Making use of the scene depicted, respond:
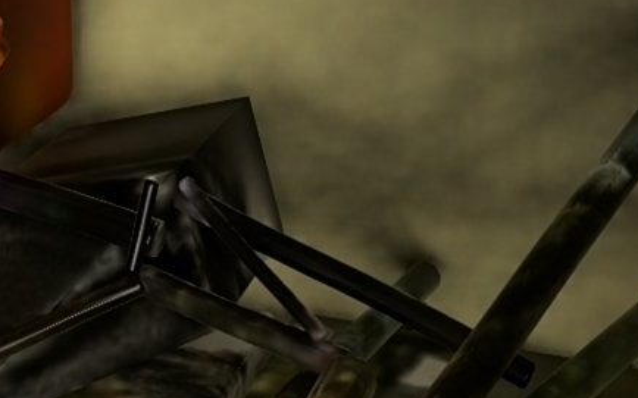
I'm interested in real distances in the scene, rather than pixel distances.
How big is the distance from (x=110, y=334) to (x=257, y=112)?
0.094m

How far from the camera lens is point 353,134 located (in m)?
0.407

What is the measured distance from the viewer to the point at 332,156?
411mm

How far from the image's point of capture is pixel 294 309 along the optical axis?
0.315 metres

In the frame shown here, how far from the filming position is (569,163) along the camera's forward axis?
395mm

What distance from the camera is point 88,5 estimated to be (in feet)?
1.354

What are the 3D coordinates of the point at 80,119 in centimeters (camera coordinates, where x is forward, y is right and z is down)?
(42.7, -7.4, -2.5)

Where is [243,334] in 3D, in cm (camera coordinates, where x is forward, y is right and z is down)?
(32.1, -1.7, 3.1)

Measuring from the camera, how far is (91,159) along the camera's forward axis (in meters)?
0.385

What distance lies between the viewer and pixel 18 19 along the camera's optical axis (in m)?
0.372

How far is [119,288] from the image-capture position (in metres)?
0.332

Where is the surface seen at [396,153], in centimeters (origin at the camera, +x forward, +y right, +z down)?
(40.6, 2.2, -1.3)

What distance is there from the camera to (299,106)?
0.408 m

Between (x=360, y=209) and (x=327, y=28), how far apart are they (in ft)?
0.180
